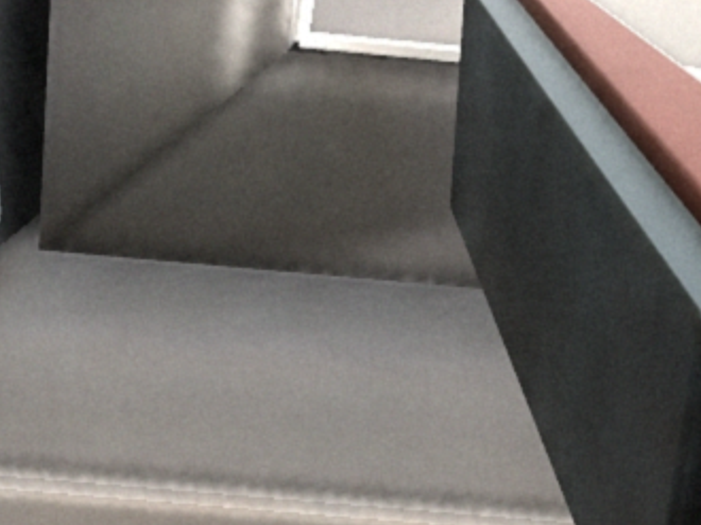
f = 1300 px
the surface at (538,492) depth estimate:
14.6 centimetres
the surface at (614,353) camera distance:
6.6 centimetres
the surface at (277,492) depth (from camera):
14.2 centimetres
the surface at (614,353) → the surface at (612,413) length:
0.3 centimetres
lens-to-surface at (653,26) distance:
13.5 centimetres
